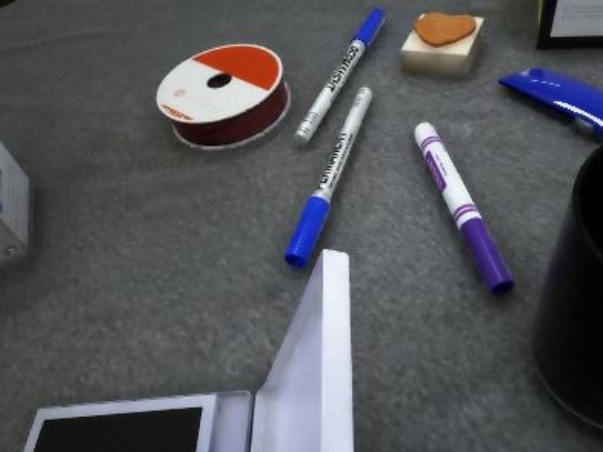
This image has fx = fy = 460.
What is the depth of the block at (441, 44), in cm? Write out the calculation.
Real size ≈ 5.7 cm
Opposite edges: (406, 41), (478, 48)
Size in pixels = √((478 - 406)² + (48 - 41)²) = 72 px
Distance from the camera = focal length · real size / size in pixels = 460 · 5.7 / 72 = 36.4 cm
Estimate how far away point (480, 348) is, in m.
0.235
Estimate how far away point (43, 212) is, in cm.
34.2
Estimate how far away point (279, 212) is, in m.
0.306
